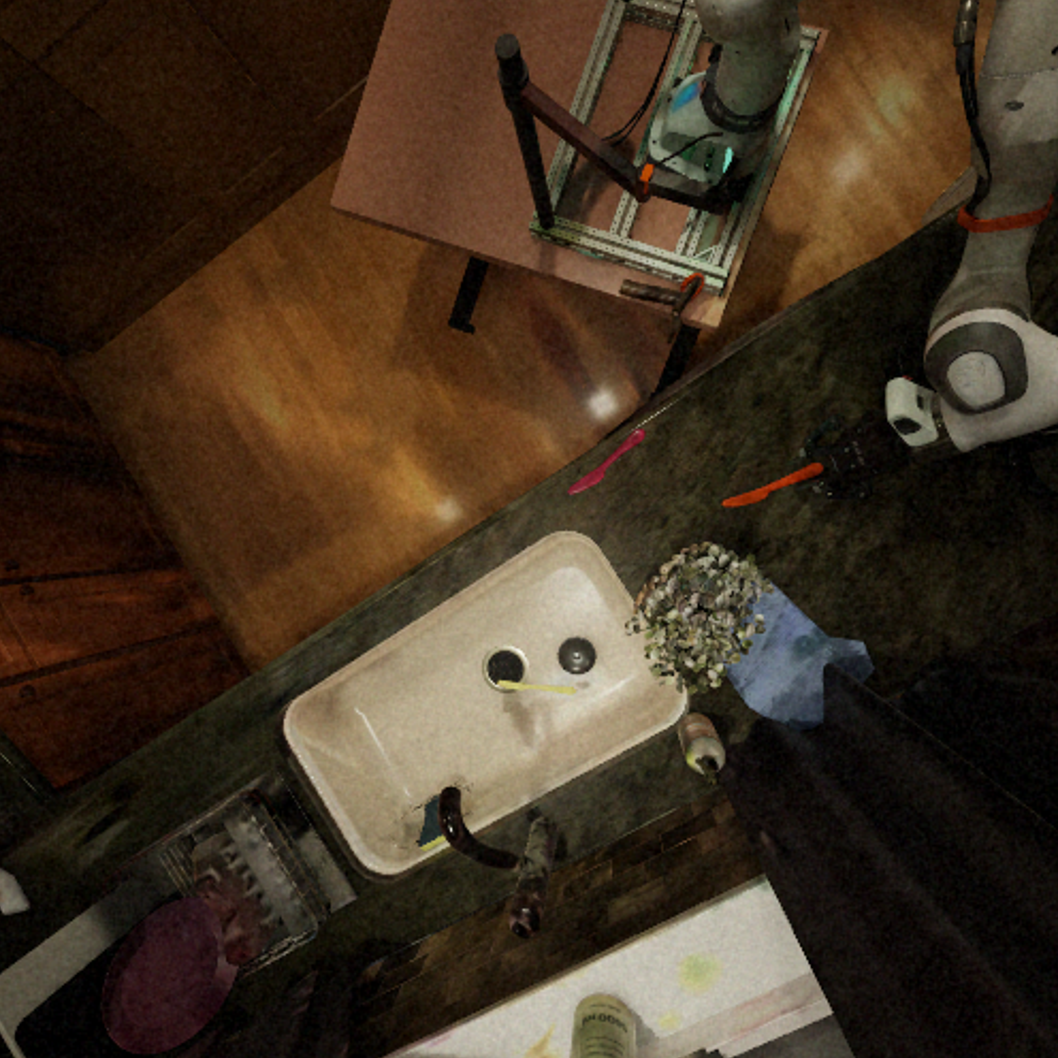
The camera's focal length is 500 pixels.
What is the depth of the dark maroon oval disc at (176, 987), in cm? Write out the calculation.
Real size ≈ 20.4 cm
Edges: (127, 938), (208, 1020)
Size in the image = sqrt((208 - 127)^2 + (1020 - 938)^2) = 115 px
Depth = focal length * real size / size in the image = 500 * 20.4 / 115 = 88.7 cm
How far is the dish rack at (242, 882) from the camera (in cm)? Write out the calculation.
Real size ≈ 32.3 cm
Edges: (186, 821), (272, 959)
Size in the image = sqrt((272 - 186)^2 + (959 - 821)^2) = 163 px
Depth = focal length * real size / size in the image = 500 * 32.3 / 163 = 99.1 cm
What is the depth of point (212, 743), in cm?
102.2
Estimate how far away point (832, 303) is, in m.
0.831
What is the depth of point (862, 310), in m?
0.826
